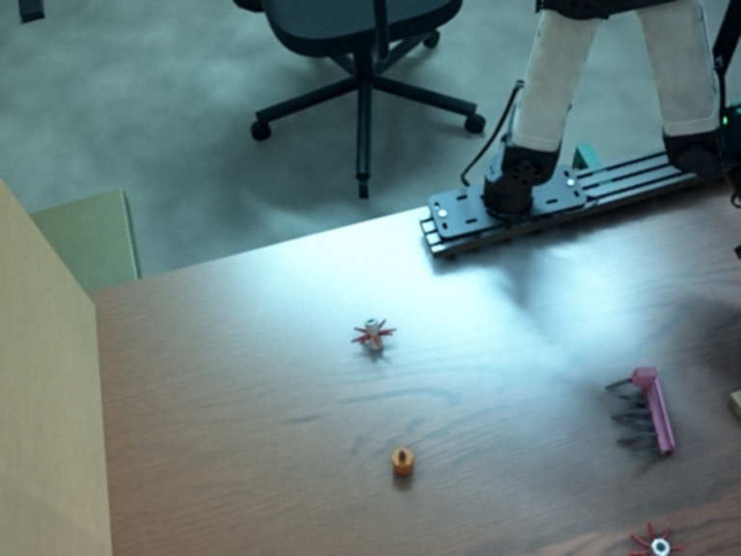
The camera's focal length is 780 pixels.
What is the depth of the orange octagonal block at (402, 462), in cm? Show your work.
Real size ~ 3.3 cm
Edge pixels: (400, 446), (405, 474)
Size in the image = sqrt((405 - 400)**2 + (474 - 446)**2) = 28 px
Depth = focal length * real size / size in the image = 780 * 3.3 / 28 = 91.9 cm
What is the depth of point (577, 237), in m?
1.044
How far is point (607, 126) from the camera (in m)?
2.117
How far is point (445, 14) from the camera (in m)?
1.734
